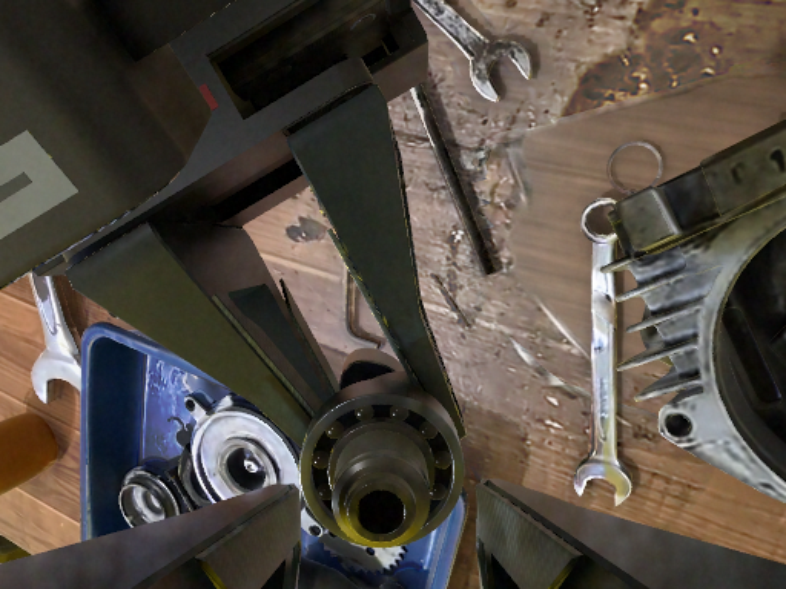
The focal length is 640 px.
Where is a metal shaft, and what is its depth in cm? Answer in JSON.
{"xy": [372, 491], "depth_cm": 12.0}
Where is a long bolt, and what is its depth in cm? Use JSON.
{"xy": [472, 226], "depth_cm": 32.6}
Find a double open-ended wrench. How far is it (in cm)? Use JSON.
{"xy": [468, 36], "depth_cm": 30.4}
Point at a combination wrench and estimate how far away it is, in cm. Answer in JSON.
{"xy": [605, 287], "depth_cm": 30.8}
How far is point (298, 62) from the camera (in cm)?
13.0
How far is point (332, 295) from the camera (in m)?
0.381
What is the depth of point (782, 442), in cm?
19.1
